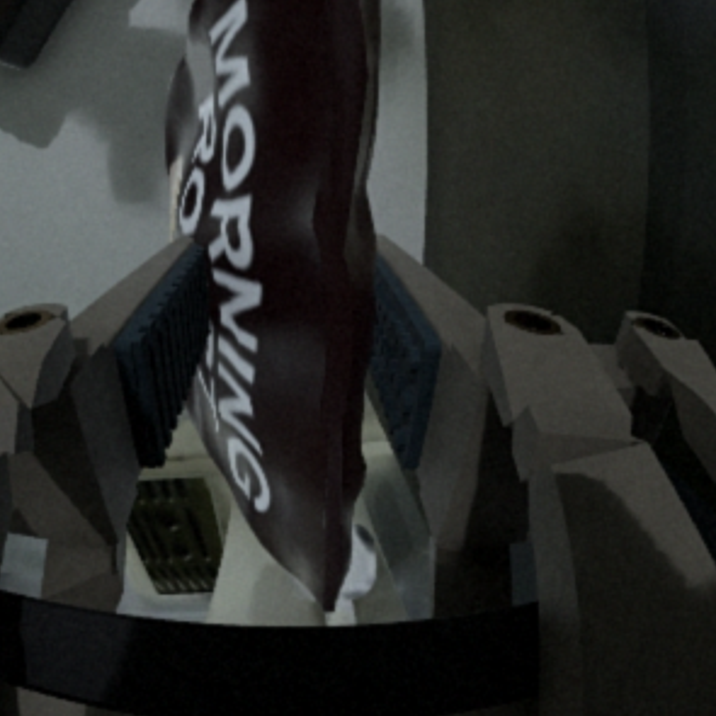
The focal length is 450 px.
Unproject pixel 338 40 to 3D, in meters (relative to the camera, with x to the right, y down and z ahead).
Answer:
(-0.001, -0.036, 0.043)

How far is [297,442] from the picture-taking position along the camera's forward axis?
0.225 ft

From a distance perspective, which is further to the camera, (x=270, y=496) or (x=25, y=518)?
(x=270, y=496)

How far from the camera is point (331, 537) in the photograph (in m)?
0.073

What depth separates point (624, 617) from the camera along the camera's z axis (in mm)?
14

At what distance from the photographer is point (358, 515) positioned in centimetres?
24.7

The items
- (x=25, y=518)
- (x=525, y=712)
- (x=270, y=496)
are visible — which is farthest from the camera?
(x=270, y=496)

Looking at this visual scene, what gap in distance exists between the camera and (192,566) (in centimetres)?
34.3

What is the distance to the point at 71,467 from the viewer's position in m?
0.037

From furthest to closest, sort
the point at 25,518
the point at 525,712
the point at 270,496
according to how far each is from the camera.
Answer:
the point at 270,496 → the point at 25,518 → the point at 525,712

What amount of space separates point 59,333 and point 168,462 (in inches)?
11.61

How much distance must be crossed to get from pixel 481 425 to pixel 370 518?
226mm

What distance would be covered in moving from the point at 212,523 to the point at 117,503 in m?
0.313

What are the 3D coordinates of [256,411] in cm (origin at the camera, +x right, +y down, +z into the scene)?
(-1.7, 0.9, 7.5)

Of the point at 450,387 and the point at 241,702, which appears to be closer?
the point at 241,702

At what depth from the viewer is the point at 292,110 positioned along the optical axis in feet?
0.173

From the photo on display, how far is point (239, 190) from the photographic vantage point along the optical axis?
66 millimetres

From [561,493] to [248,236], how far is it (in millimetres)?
58

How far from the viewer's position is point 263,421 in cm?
7.4

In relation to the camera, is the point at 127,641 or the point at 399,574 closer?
the point at 127,641

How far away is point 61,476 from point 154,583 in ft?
1.302

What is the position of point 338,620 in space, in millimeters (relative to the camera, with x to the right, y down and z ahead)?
(-4, 95, 145)

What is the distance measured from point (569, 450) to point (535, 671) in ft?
0.044
